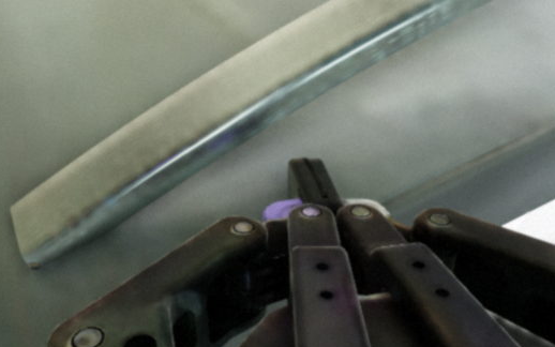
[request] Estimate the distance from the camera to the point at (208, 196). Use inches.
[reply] 7.3
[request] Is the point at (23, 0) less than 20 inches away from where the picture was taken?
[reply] Yes.
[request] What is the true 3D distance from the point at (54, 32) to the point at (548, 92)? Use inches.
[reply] 9.5
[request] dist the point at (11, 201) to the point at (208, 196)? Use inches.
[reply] 3.3
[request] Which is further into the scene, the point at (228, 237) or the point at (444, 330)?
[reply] point at (228, 237)
